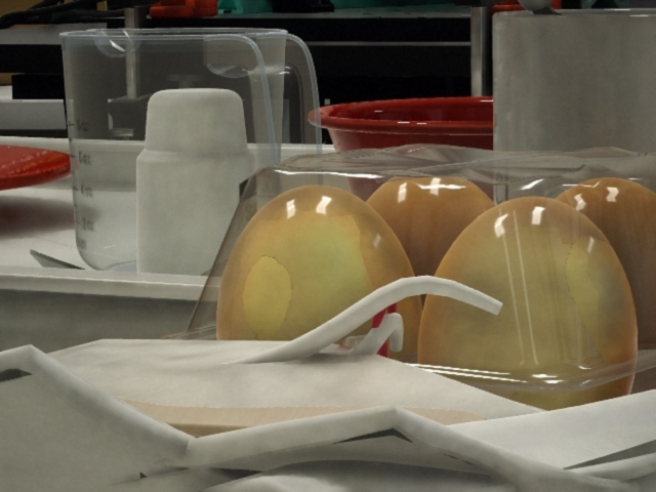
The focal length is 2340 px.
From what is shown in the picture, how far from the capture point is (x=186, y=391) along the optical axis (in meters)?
0.473

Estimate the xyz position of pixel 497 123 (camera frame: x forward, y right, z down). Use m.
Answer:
(0.690, 0.050, -0.036)

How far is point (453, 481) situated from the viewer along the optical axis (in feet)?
1.160

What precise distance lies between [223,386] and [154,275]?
0.182 metres

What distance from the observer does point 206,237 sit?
716 millimetres

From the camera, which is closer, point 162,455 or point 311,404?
point 162,455

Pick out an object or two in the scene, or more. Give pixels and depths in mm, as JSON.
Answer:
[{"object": "brown egg", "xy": [616, 339], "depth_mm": 488}]

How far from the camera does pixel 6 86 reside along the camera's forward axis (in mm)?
2235

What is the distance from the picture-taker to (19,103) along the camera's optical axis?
6.578 feet

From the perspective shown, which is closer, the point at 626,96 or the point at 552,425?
the point at 552,425

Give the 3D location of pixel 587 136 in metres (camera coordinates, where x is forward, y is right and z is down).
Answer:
(0.661, 0.073, -0.031)

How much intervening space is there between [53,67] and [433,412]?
90.6cm

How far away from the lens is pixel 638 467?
15.31 inches

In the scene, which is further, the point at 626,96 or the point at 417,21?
the point at 417,21

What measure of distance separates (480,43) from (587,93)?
531 mm

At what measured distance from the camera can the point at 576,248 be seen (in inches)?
19.21

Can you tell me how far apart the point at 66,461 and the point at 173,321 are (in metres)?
0.293

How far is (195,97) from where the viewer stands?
2.349 feet
